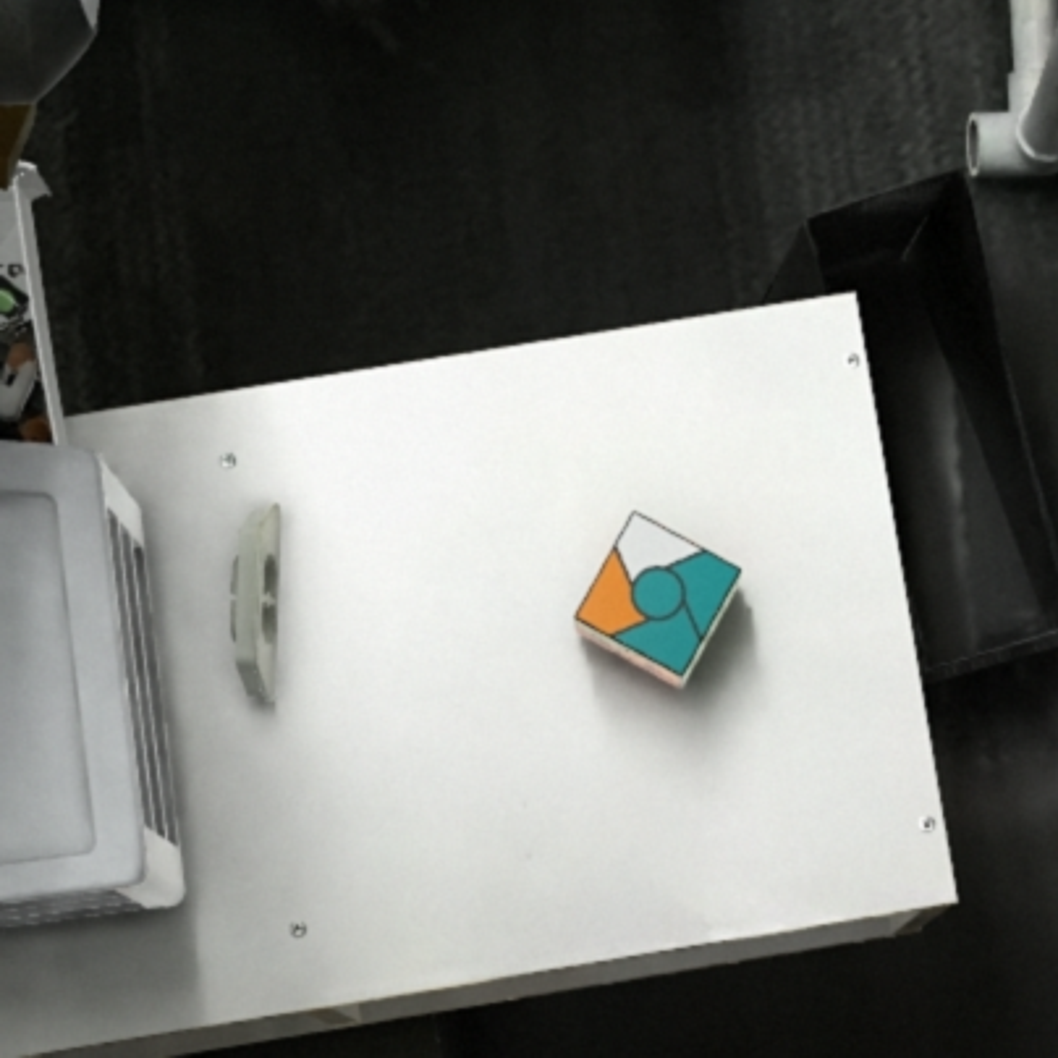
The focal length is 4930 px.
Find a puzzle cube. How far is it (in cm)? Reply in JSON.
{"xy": [642, 593], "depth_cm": 228.1}
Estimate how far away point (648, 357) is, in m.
2.36
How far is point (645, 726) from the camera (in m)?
2.33
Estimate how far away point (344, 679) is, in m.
2.33
